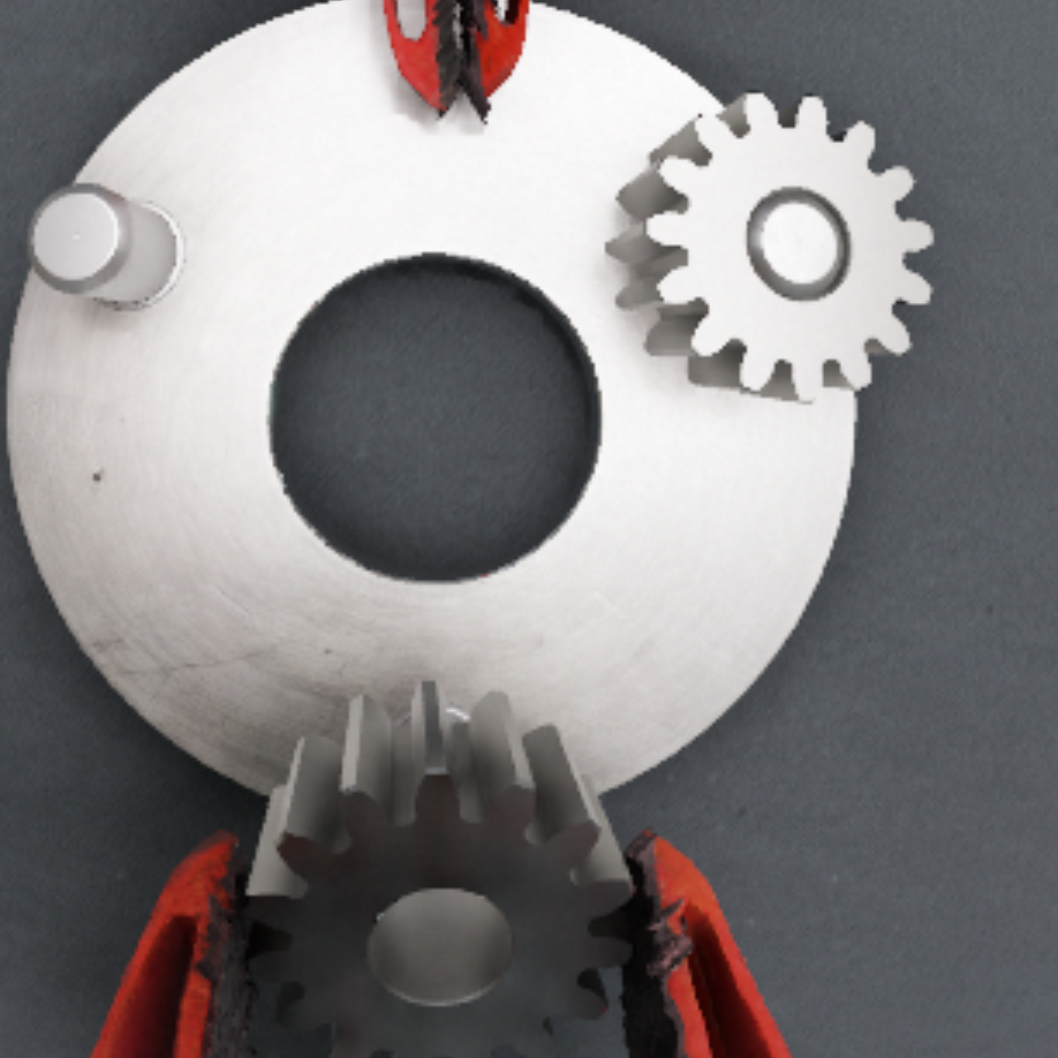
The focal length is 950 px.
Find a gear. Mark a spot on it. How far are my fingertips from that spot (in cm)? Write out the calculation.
Where the fingertips would meet: pixel (435, 874), depth ~ 11.3 cm
Gear: pixel (451, 883), depth ~ 9.4 cm
Ahead = object depth - fingertip depth = 9.4 - 11.3 = -1.9 cm
Right of the fingertips ~ 0.1 cm
Down from the fingertips ~ -0.4 cm
Total distance = sqrt(ahead**2 + right**2 + down**2) = sqrt((-1.9)**2 + 0.1**2 + (-0.4)**2) = 1.9 cm
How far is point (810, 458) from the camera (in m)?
0.141
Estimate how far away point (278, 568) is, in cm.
14.7
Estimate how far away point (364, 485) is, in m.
0.151
